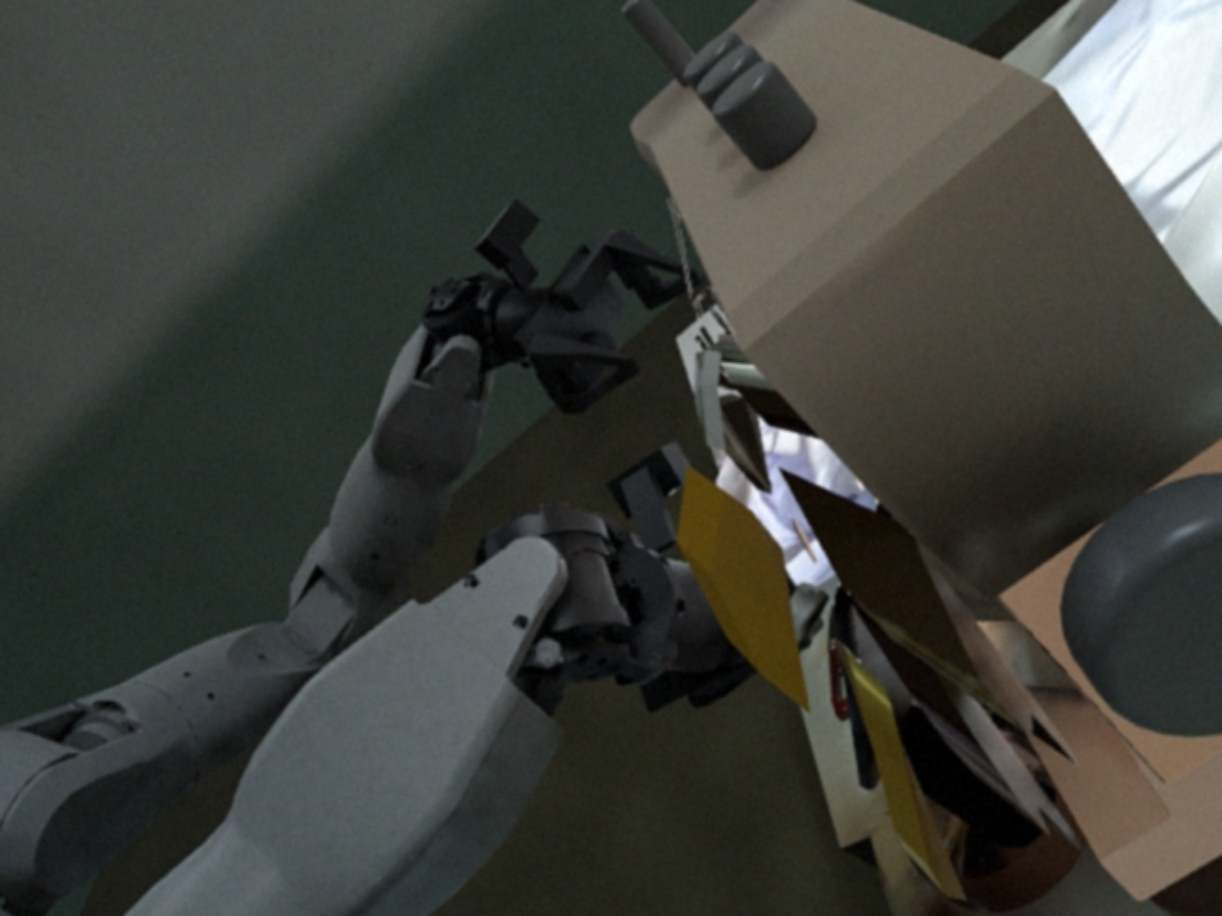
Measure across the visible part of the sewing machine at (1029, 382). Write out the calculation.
True size: about 12.9 cm
Opposite edges: (818, 540), (1180, 270)
Size in the image = sqrt((1180 - 818)^2 + (540 - 270)^2) = 452 px
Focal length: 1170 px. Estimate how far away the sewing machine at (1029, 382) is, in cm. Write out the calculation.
Depth = focal length * true size / size in the image = 1170 * 12.9 / 452 = 33.4 cm
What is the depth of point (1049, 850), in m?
0.524
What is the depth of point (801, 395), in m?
0.337
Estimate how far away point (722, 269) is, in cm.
36.1
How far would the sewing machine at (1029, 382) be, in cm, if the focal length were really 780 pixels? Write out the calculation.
Depth = focal length * true size / size in the image = 780 * 12.9 / 452 = 22.3 cm
